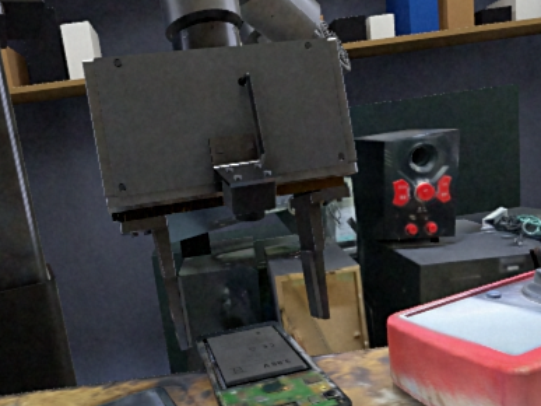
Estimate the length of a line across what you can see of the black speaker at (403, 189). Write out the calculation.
Physical size ≈ 23.3 cm
Endpoints: (402, 239), (406, 130)
Size in the image = sqrt((406 - 402)^2 + (239 - 130)^2) = 109 px
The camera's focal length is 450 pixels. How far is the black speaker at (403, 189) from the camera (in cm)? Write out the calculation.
Distance = focal length * physical size / size in the image = 450 * 23.3 / 109 = 96.2 cm
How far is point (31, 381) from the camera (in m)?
0.640
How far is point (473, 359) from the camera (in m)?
0.217
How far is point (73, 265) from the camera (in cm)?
179.2
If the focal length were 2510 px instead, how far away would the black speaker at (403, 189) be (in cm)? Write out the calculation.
Distance = focal length * physical size / size in the image = 2510 * 23.3 / 109 = 536.5 cm
